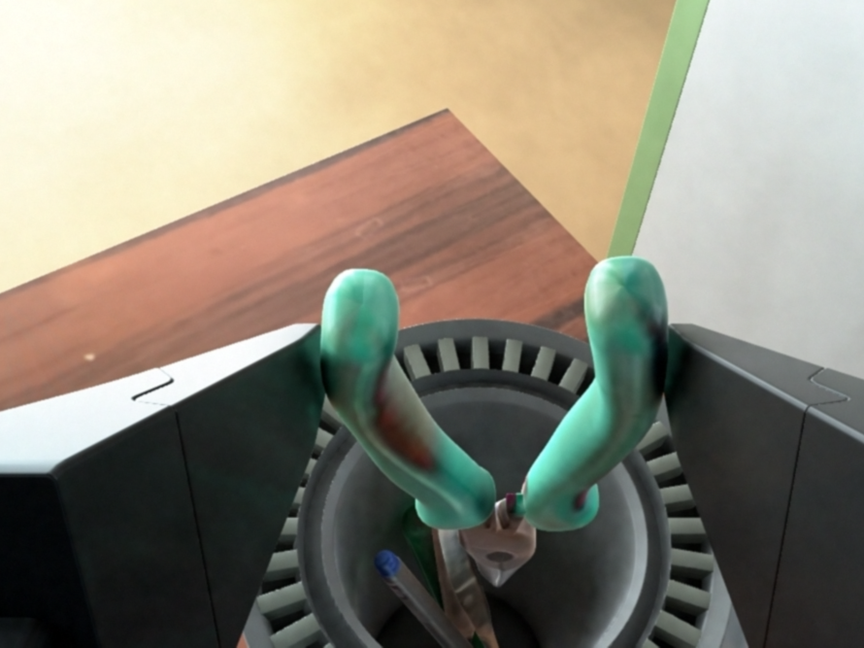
From the hand's current position, the pen is to the left.
In the end effector's own frame, reaching point x=684, y=534 takes a move of 5.8 cm to the right, 13.4 cm down and 11.0 cm forward.
Relative to the end effector, point x=523, y=303 falls on the right.
The gap from the gripper tips to point x=448, y=497 is around 5.1 cm.
Ignoring sideways offset, the pen is ahead of the fingertips along the tool axis by 11.6 cm.
To line the gripper up with the pen in its own frame, it must move 15.0 cm down.
